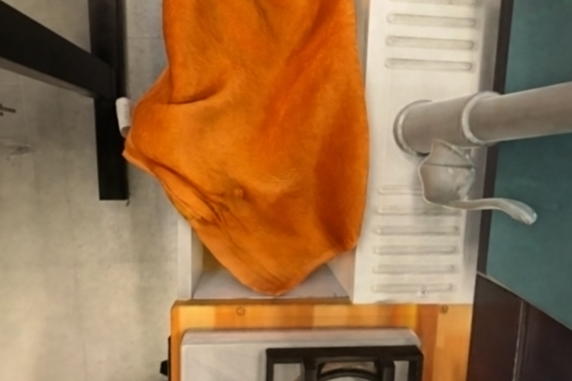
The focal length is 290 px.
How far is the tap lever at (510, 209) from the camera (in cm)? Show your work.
Physical size: about 4.3 cm
Endpoints: (463, 200), (537, 215)
Apparent size = sqrt((537 - 463)^2 + (215 - 200)^2) = 76 px
Distance = focal length * physical size / apparent size = 290 * 4.3 / 76 = 16.4 cm
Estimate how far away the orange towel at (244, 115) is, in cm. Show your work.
Physical size: about 22.5 cm
Endpoints: (149, 89), (369, 150)
Apparent size = sqrt((369 - 149)^2 + (150 - 89)^2) = 228 px
Distance = focal length * physical size / apparent size = 290 * 22.5 / 228 = 28.6 cm
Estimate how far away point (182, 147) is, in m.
0.238
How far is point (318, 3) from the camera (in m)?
0.279
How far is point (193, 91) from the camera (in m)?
0.245
